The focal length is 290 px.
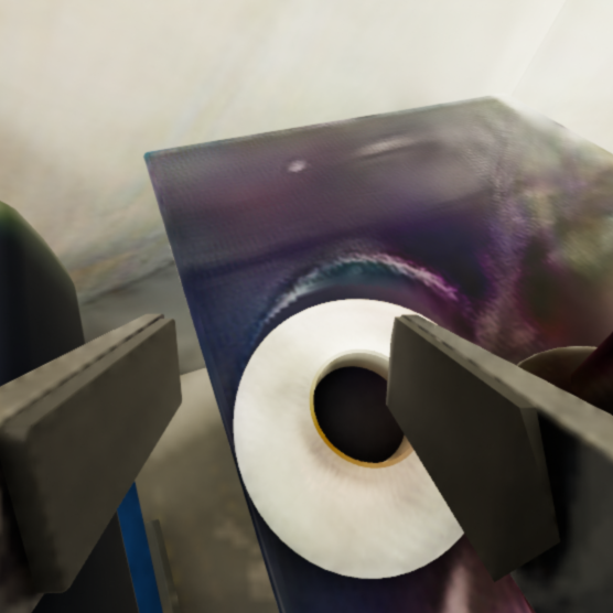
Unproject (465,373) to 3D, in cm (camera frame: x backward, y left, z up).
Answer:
(-4.3, -2.4, -1.0)

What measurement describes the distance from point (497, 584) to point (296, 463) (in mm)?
73

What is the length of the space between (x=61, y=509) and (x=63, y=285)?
13.4cm

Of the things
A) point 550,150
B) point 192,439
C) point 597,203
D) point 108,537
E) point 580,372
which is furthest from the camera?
point 192,439

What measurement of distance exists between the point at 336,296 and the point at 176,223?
106 millimetres

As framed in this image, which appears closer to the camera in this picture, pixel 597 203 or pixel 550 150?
pixel 597 203

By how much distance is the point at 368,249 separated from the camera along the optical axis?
16.8 cm

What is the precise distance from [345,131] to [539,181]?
0.507 ft

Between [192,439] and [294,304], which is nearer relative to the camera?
[294,304]

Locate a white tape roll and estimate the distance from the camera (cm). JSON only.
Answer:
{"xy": [345, 527], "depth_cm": 8.3}

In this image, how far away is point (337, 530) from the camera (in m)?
0.08

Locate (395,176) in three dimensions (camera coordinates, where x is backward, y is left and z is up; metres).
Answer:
(-0.211, -0.065, 0.096)

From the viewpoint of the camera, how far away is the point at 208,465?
2.311 feet

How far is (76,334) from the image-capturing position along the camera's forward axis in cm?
12.3

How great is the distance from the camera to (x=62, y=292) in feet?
0.41

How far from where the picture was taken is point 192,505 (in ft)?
2.16

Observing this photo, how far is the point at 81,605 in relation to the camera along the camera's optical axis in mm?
64

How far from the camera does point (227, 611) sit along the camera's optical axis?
571mm
